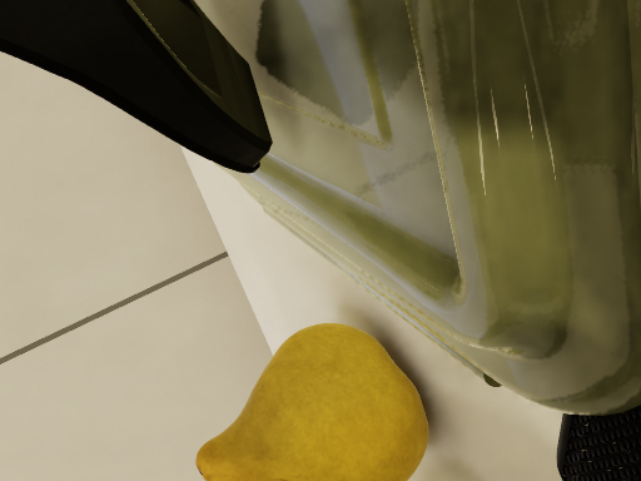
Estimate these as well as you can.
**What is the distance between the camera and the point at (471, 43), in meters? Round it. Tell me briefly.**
It's about 0.06 m away.

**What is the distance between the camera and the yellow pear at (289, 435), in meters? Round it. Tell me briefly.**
It's about 0.27 m away.

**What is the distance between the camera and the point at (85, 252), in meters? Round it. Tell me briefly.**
It's about 0.53 m away.

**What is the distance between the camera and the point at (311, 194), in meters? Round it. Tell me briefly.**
It's about 0.12 m away.

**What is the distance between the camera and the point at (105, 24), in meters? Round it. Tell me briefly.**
It's about 0.08 m away.

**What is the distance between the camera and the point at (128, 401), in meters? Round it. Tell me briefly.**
It's about 0.55 m away.

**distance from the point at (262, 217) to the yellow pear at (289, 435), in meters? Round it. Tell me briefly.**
It comes to 0.16 m.

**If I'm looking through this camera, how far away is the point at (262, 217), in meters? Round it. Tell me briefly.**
0.41 m or so.

